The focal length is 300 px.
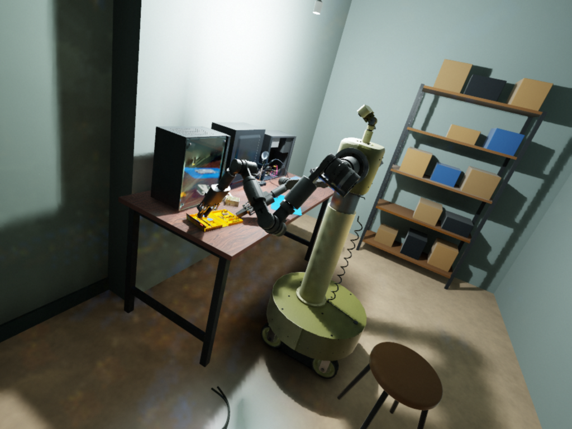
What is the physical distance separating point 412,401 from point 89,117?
190.1 cm

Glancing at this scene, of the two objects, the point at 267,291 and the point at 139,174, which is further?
the point at 267,291

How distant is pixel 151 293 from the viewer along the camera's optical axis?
1982mm

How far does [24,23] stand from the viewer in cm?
109.1

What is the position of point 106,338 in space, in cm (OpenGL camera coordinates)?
(-97.4, -67.1, -160.3)

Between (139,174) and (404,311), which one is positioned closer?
(139,174)

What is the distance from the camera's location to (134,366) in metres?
1.50

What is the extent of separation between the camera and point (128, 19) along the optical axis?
51.48 inches

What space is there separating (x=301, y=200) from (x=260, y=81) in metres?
1.48

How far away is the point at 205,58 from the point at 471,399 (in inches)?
102.46

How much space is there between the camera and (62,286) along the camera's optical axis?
1637 millimetres

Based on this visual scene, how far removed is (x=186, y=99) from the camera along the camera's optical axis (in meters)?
1.67

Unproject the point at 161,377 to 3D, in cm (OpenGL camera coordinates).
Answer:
(-62.5, -81.8, -148.0)

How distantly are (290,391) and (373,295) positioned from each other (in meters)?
1.30

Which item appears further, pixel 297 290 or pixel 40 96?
pixel 297 290

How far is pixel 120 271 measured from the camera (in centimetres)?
181.3

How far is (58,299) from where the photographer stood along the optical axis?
163.7 cm

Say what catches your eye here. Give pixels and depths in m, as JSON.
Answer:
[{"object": "computer case", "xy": [197, 169], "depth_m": 1.519}, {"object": "yellow tool kit case", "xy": [220, 220], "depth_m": 1.536}]
